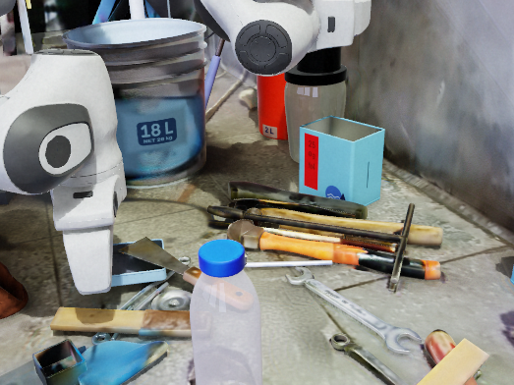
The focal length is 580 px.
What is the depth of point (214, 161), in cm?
116.1
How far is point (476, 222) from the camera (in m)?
0.869
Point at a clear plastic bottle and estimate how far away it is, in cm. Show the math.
Position in the image: (217, 354)
Edges: (191, 333), (261, 331)
Size in pixels = sqrt((261 - 191)**2 + (333 - 331)**2) = 70 px
Actual size ~ 6.1 cm
Distance = focal length * actual size / size in pixels = 580 * 6.1 / 70 = 50.5 cm
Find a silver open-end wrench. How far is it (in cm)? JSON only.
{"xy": [377, 326], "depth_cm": 65.8}
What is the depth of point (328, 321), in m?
0.684
